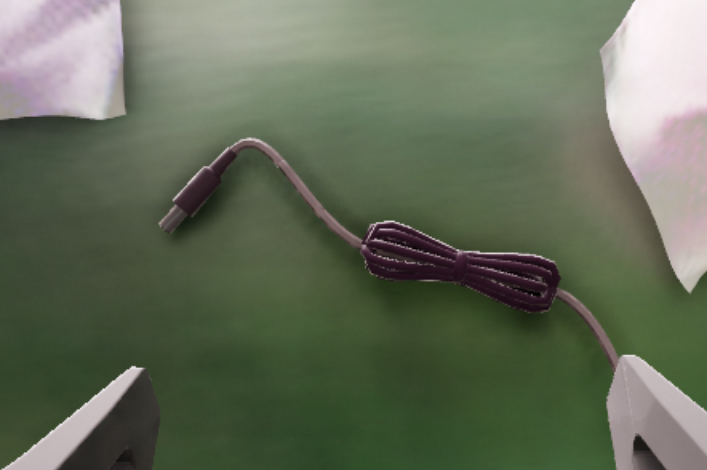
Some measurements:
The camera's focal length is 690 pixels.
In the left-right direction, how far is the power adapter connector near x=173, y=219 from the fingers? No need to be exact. Roughly 3 inches left.
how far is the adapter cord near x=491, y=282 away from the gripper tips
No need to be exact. Roughly 4 inches.
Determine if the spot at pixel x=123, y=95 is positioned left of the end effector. Yes
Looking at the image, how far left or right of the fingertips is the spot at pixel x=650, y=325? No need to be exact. Should be 4 inches right.
